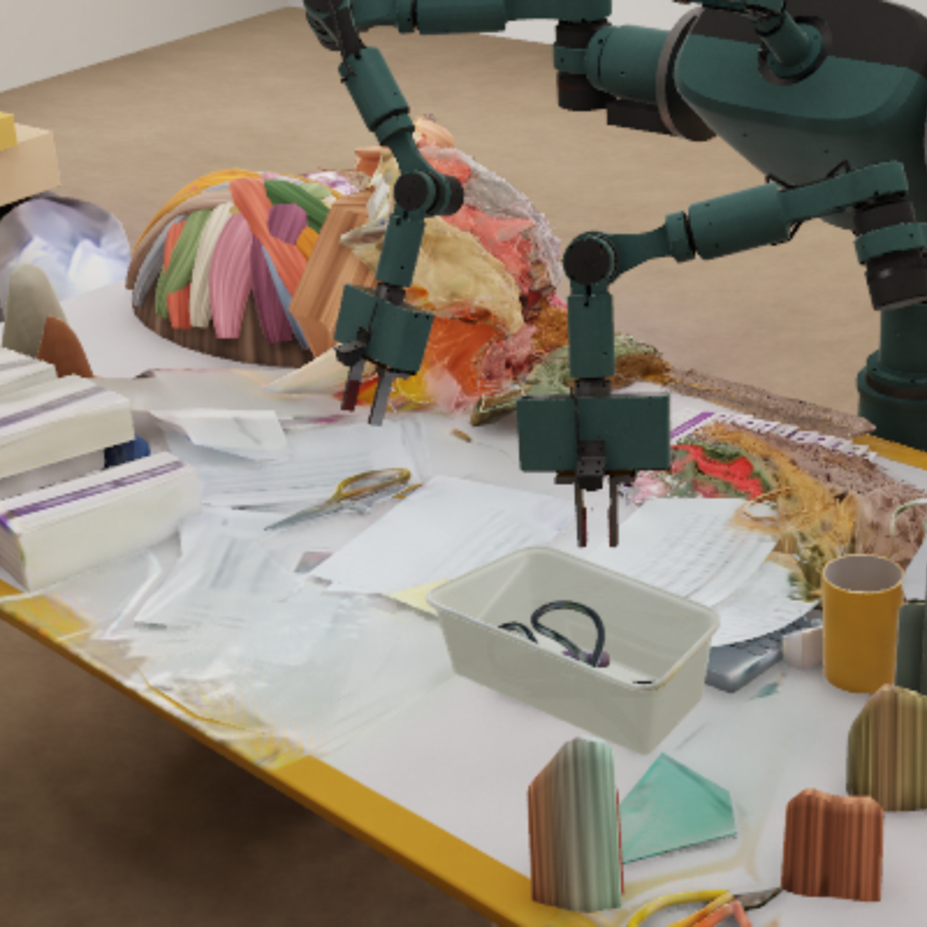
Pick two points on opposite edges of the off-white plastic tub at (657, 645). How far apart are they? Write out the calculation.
Actual size ≈ 29.8 cm
Edges: (445, 582), (701, 692)
Apparent size = √((701 − 445)² + (692 − 582)²) = 279 px
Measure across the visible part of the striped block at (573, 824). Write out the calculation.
Actual size ≈ 8.2 cm
Edges: (528, 826), (620, 822)
Apparent size = √((620 − 528)² + (826 − 822)²) = 92 px
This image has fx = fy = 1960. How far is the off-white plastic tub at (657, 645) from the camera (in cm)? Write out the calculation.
Distance from the camera = focal length × actual size ÷ apparent size = 1960 × 29.8 ÷ 279 = 209.3 cm
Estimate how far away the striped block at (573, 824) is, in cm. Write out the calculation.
Distance from the camera = focal length × actual size ÷ apparent size = 1960 × 8.2 ÷ 92 = 174.7 cm
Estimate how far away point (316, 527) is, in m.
2.423
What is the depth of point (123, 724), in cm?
324.8
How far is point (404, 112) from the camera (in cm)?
245.7
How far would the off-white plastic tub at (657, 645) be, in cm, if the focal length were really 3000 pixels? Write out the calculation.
Distance from the camera = focal length × actual size ÷ apparent size = 3000 × 29.8 ÷ 279 = 320.4 cm
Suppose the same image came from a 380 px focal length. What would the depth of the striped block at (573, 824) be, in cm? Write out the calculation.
Distance from the camera = focal length × actual size ÷ apparent size = 380 × 8.2 ÷ 92 = 33.9 cm
